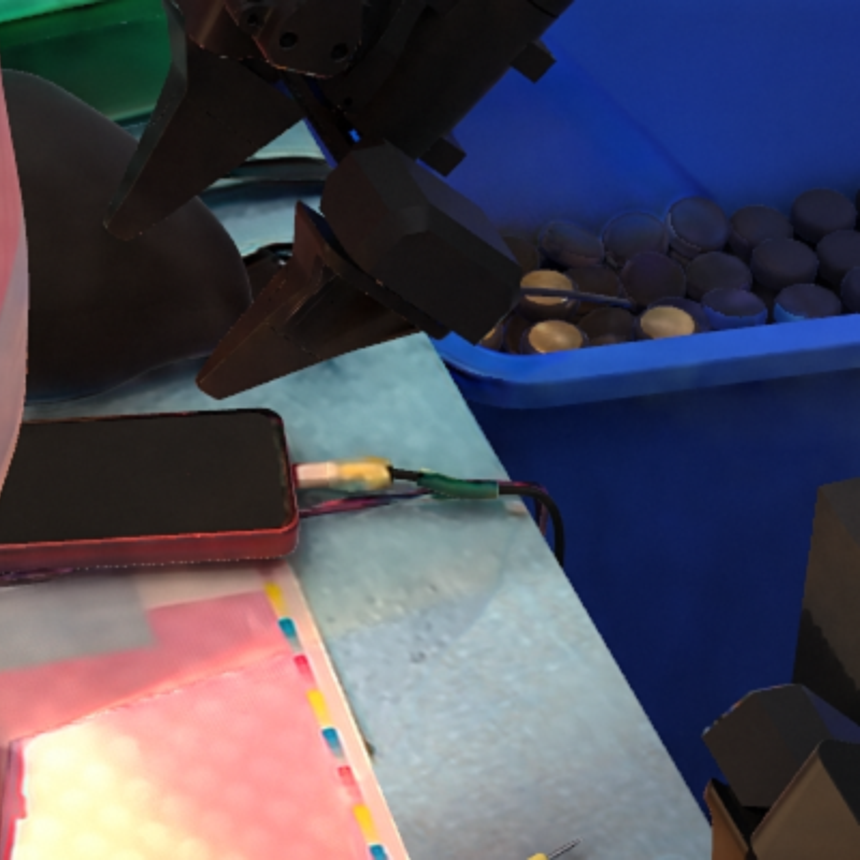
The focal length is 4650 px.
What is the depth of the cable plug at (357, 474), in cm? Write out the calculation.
Physical span ≈ 3.8 cm
Opposite edges: (292, 474), (393, 474)
Span in the image = 393 - 292 = 101 px
Distance = focal length * physical span / span in the image = 4650 * 3.8 / 101 = 175.0 cm
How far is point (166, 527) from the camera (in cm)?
173.8
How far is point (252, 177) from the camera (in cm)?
189.9
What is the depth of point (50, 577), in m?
1.74
